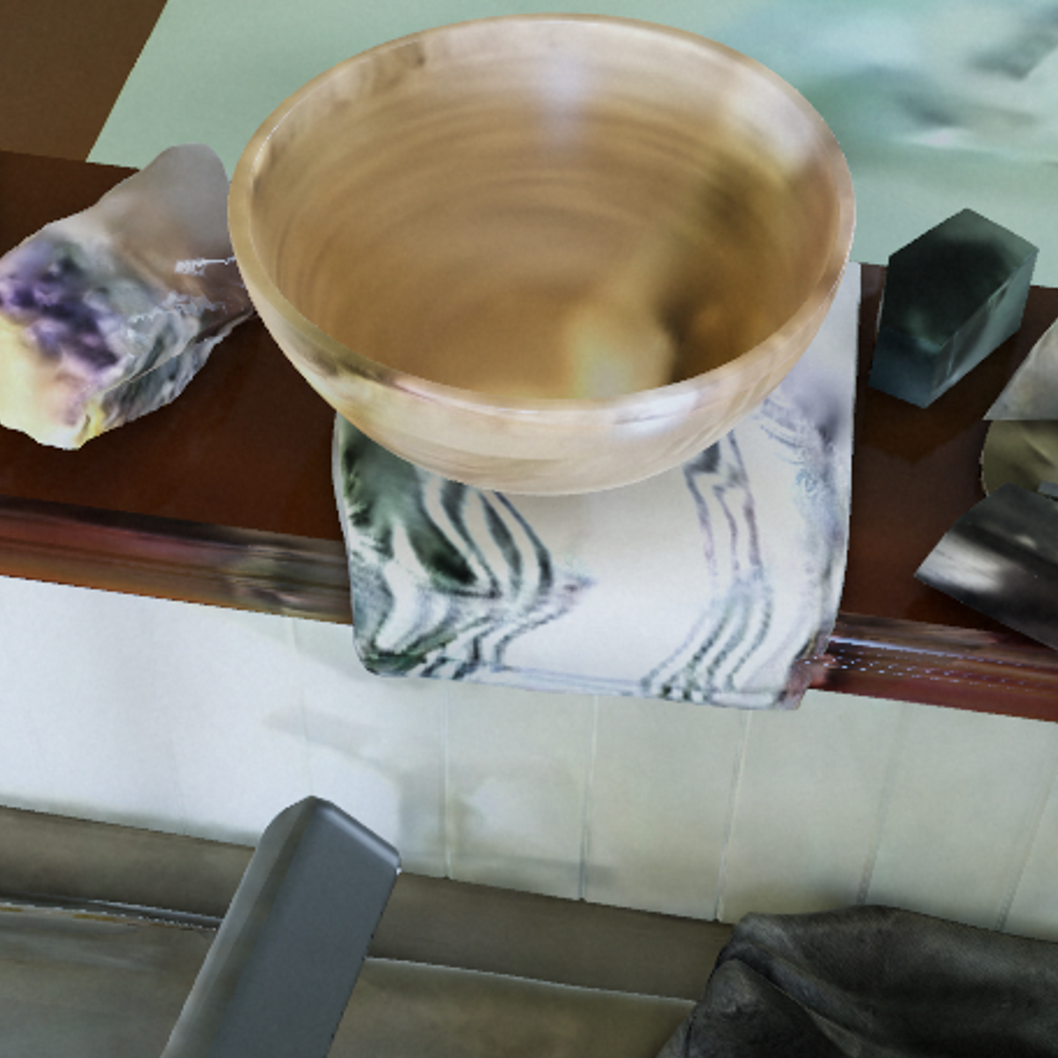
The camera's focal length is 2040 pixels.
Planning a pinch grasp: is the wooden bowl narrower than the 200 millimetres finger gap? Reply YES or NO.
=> NO
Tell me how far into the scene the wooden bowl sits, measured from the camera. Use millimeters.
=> 1036 millimetres, roughly.
